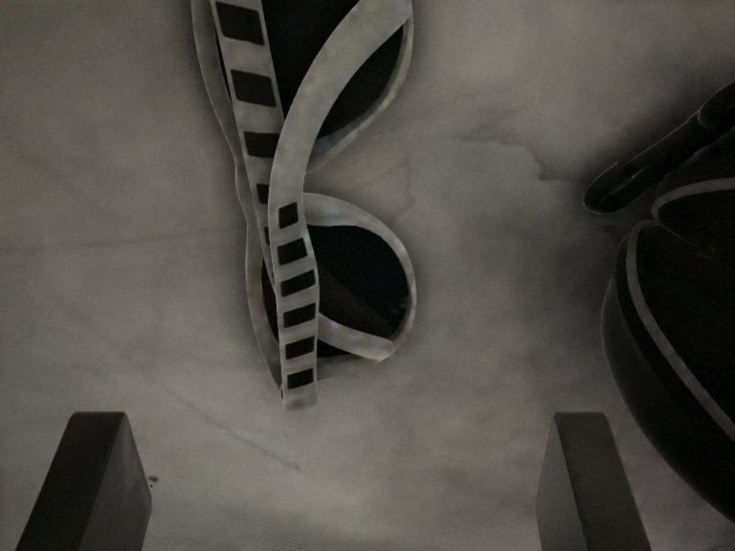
Need depth of the point at (x=675, y=27) from the camera. Give it in centimeters.
16.6cm
Report the depth value at the white sunglasses near (x=292, y=119). Give it in centimeters.
13.4cm
How far is the white sunglasses near (x=292, y=119) located from the point at (x=452, y=255) (centimeters)?
7.8cm
The point at (x=60, y=401) or the point at (x=474, y=546), which one's closer?
the point at (x=60, y=401)
